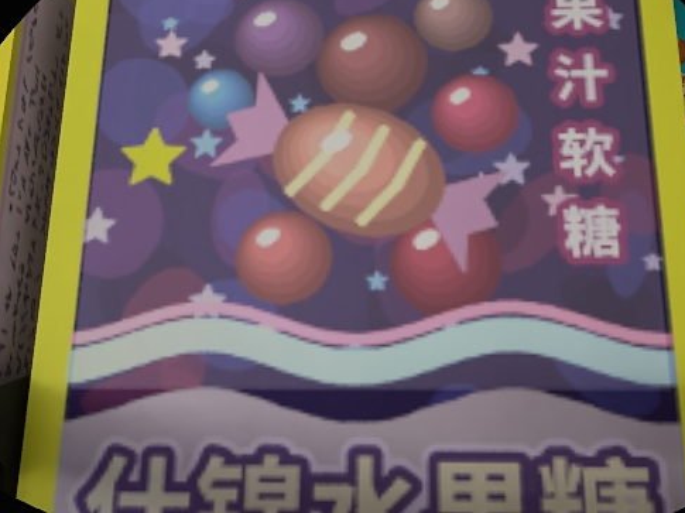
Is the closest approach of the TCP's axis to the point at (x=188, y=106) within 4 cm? no
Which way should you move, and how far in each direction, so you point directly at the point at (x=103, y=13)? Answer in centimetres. left by 4.3, up by 5.6
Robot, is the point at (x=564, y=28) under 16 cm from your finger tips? yes
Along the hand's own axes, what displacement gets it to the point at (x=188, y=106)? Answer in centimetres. left by 2.8, up by 4.3, forward by 2.0
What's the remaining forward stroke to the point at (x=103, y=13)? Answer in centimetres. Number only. 3.2
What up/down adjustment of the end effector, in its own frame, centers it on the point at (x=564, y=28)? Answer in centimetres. up by 5.4
